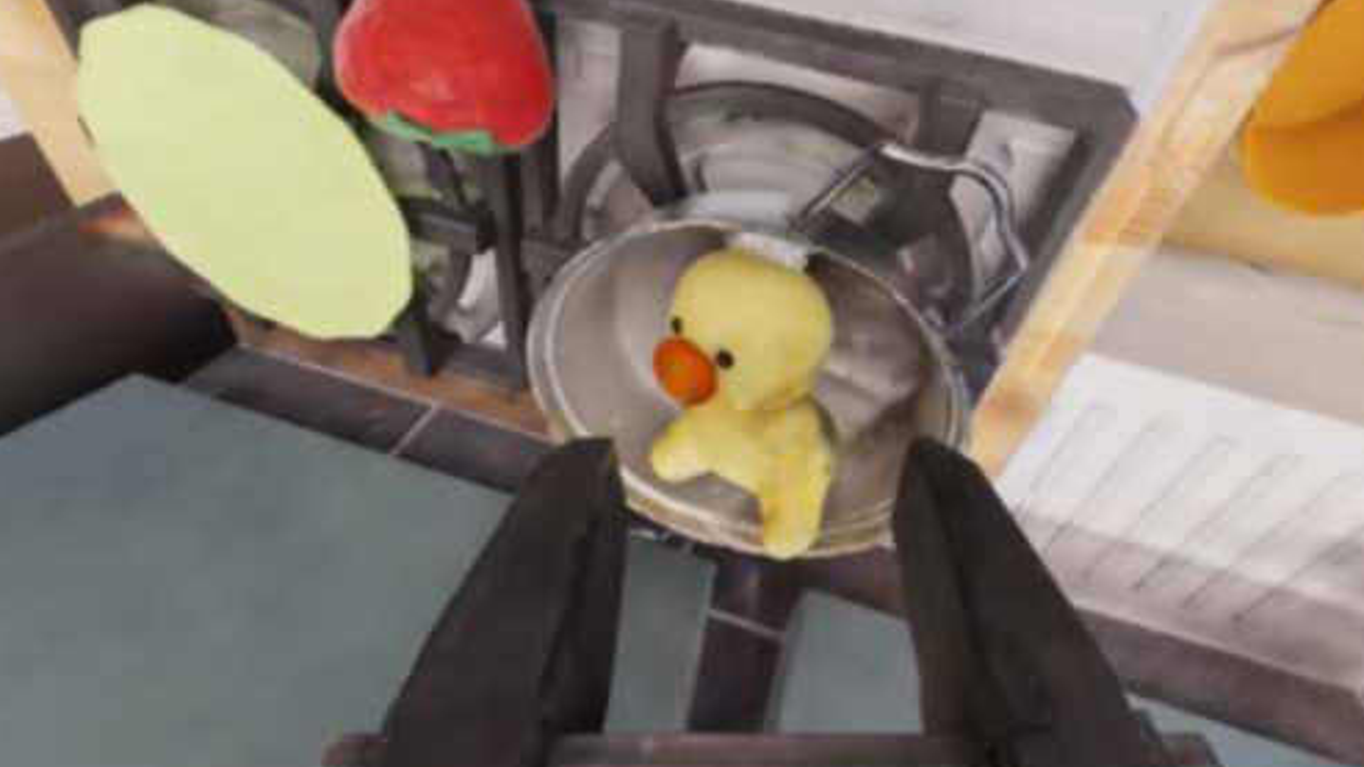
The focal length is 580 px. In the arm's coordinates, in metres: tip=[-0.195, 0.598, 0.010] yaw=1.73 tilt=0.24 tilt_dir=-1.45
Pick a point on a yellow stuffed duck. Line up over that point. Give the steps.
Yellow stuffed duck: pixel (773, 314)
Going straight down, the gripper lands at: (786, 383)
Error right in the picture ≈ -0.004 m
Error up in the picture ≈ 0.015 m
Picture right, in the arm's axes = (cos(yaw), sin(yaw)) = (cos(1.73), sin(1.73)) = (-0.159, 0.987)
Picture up, in the arm's axes = (-sin(yaw), cos(yaw)) = (-0.987, -0.159)
Move = error right · picture right + error up · picture up = -0.004 · (-0.159, 0.987) + 0.015 · (-0.987, -0.159) = (-0.014, -0.006) m
Goal = tip + move = (-0.195, 0.598) + (-0.014, -0.006) = (-0.209, 0.592) m
Distance to move = √((-0.014)² + (-0.006)²) = 0.015 m
Lined up before moving (within 0.02 m)? 0.015 < 0.02, so yes
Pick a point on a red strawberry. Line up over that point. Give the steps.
Red strawberry: pixel (427, 4)
Going straight down, the gripper lands at: (786, 383)
Error right in the picture ≈ -0.069 m
Error up in the picture ≈ 0.066 m
Picture right, in the arm's axes = (cos(yaw), sin(yaw)) = (cos(1.73), sin(1.73)) = (-0.159, 0.987)
Picture up, in the arm's axes = (-sin(yaw), cos(yaw)) = (-0.987, -0.159)
Move = error right · picture right + error up · picture up = -0.069 · (-0.159, 0.987) + 0.066 · (-0.987, -0.159) = (-0.054, -0.079) m
Goal = tip + move = (-0.195, 0.598) + (-0.054, -0.079) = (-0.249, 0.519) m
Distance to move = √((-0.054)² + (-0.079)²) = 0.096 m
Lined up before moving (within 0.02 m)? 0.096 ≥ 0.02, so no
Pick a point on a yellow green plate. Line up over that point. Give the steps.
Yellow green plate: pixel (142, 87)
Going straight down, the gripper lands at: (786, 383)
Error right in the picture ≈ -0.175 m
Error up in the picture ≈ 0.041 m
Picture right, in the arm's axes = (cos(yaw), sin(yaw)) = (cos(1.73), sin(1.73)) = (-0.159, 0.987)
Picture up, in the arm's axes = (-sin(yaw), cos(yaw)) = (-0.987, -0.159)
Move = error right · picture right + error up · picture up = -0.175 · (-0.159, 0.987) + 0.041 · (-0.987, -0.159) = (-0.013, -0.179) m
Goal = tip + move = (-0.195, 0.598) + (-0.013, -0.179) = (-0.208, 0.419) m
Distance to move = √((-0.013)² + (-0.179)²) = 0.179 m
Lined up before moving (within 0.02 m)? 0.179 ≥ 0.02, so no
